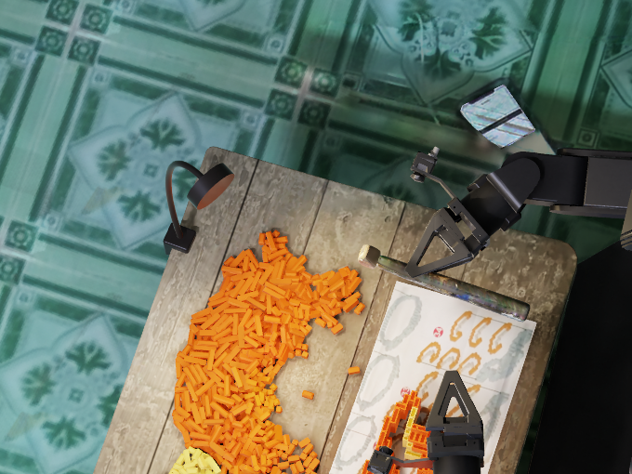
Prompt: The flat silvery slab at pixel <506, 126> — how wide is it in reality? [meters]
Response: 0.07 metres

